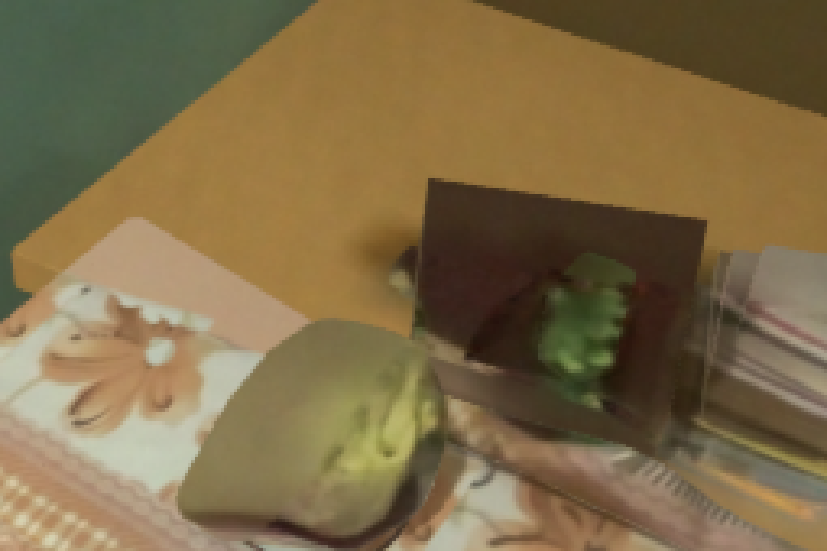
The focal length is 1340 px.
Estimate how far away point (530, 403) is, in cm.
109.1
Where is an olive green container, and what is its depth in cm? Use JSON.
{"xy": [293, 458], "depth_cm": 67.0}
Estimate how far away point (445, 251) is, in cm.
117.1
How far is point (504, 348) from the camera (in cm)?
108.4
